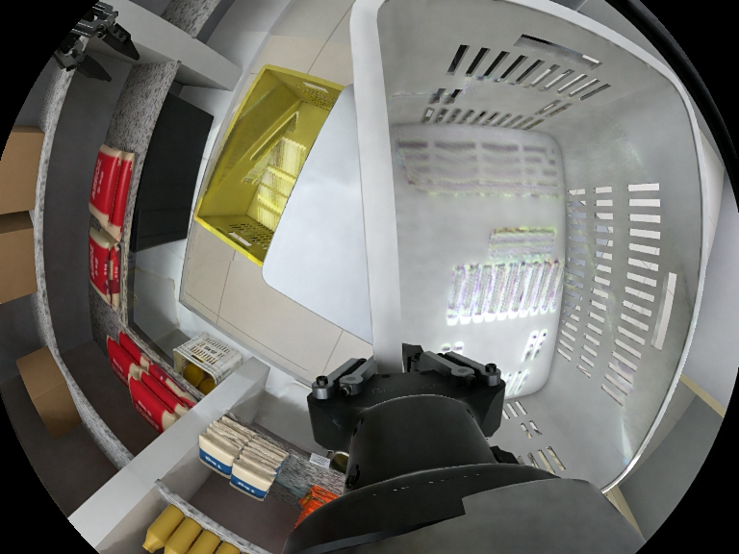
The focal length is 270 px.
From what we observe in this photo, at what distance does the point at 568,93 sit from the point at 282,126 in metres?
0.963

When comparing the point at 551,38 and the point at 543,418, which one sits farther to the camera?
the point at 543,418

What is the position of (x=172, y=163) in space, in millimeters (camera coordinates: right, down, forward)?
(-1077, -619, 1091)

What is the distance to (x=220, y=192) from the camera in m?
0.799

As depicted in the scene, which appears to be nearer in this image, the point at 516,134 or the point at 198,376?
the point at 516,134

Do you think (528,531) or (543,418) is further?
(543,418)

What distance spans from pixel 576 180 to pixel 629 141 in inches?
5.51

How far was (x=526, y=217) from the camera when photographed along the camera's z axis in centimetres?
39.6

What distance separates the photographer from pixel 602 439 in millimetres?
256

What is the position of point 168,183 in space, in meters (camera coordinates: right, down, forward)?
(-1.108, -0.518, 1.120)

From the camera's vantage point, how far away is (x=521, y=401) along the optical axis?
451 mm

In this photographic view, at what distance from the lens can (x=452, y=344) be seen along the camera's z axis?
1.459 feet

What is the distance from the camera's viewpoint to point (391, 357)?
13.9cm

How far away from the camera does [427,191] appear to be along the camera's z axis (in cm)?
39.4

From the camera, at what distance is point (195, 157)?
4.075ft

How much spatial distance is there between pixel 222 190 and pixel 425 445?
0.977 metres

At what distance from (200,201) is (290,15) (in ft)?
4.728
